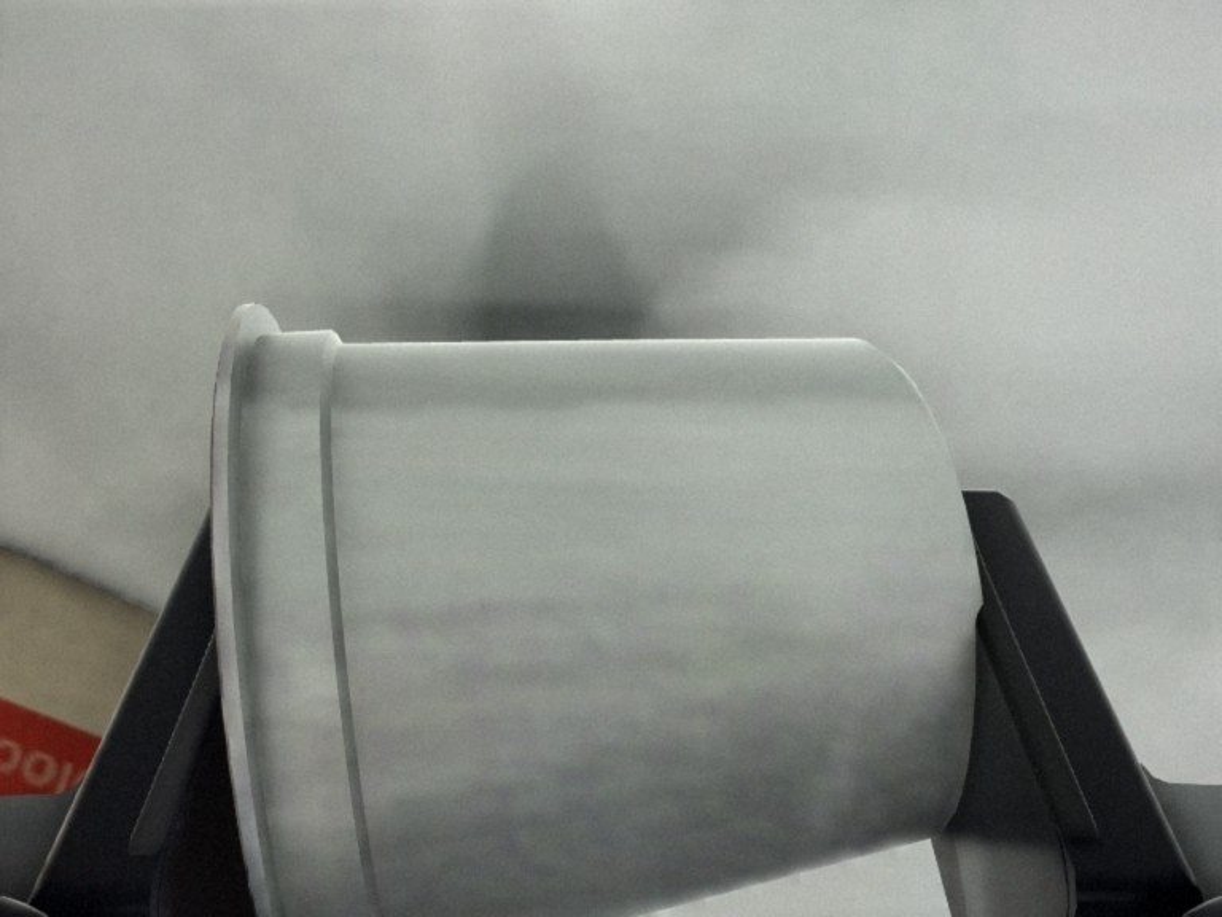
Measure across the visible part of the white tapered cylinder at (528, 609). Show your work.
Physical size ≈ 4.4 cm
Opposite edges: (215, 609), (979, 609)
Apparent size = 979 - 215 = 764 px
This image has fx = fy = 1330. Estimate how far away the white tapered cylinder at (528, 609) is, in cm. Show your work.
Distance = focal length · physical size / apparent size = 1330 · 4.4 / 764 = 7.7 cm
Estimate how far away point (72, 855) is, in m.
0.07
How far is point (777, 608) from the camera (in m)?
0.08
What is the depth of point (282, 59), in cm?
13.7
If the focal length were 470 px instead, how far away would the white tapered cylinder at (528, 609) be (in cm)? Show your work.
Distance = focal length · physical size / apparent size = 470 · 4.4 / 764 = 2.7 cm
